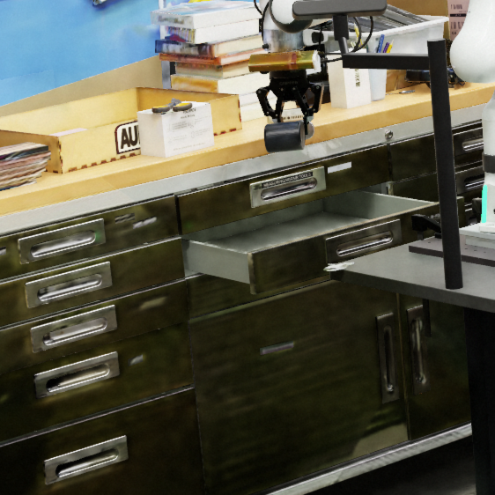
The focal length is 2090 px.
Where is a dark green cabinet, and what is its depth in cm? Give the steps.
Location: (284, 350)
Opposite edges: (286, 291), (312, 472)
Apparent size = sqrt((312 - 286)^2 + (472 - 291)^2) = 183 px
Physical size: about 41.9 cm
Distance from the camera = focal length * physical size / apparent size = 2090 * 41.9 / 183 = 478.5 cm
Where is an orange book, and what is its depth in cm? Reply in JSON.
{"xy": [232, 57], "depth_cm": 462.8}
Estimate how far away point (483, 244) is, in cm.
399.0
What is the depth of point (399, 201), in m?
4.57
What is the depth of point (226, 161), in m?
4.38
